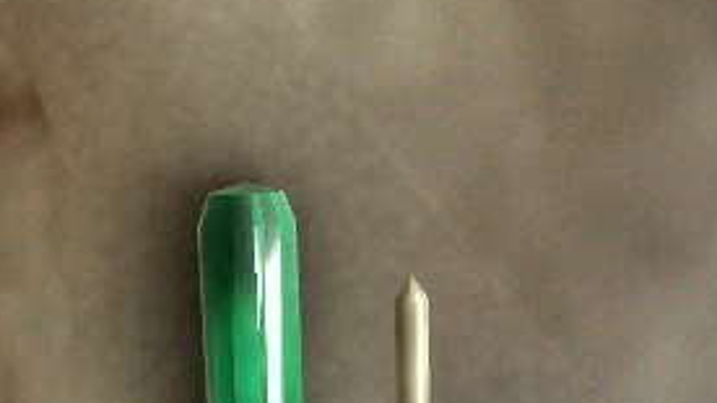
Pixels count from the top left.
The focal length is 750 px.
Please tell me the depth of the spot at pixel <261, 287> as seen from the camera. (Unit: metres)
Answer: 0.137 m
Estimate how far from the lens the green handled screwdriver near <271, 383> is. (Unit: metres)
Answer: 0.138 m
Is the spot at pixel <422, 300> more in the foreground than the spot at pixel <261, 386>? Answer yes or no.
Answer: Yes
